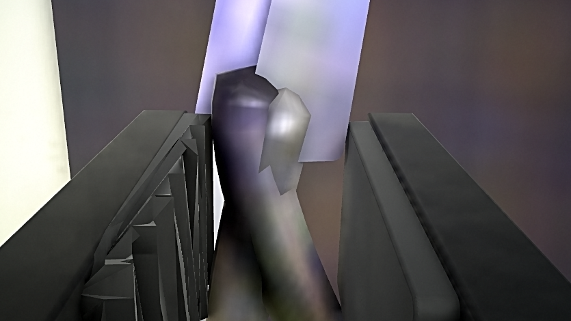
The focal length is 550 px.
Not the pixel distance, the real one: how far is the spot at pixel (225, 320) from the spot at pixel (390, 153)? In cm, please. around 3.5 centimeters
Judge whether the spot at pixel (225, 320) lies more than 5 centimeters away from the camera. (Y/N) Y
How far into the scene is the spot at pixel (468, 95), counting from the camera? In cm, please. around 18.3 centimeters
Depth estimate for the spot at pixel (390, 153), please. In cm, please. around 6.4 centimeters
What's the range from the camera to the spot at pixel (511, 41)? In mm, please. around 180 millimeters
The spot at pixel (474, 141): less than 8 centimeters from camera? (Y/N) N
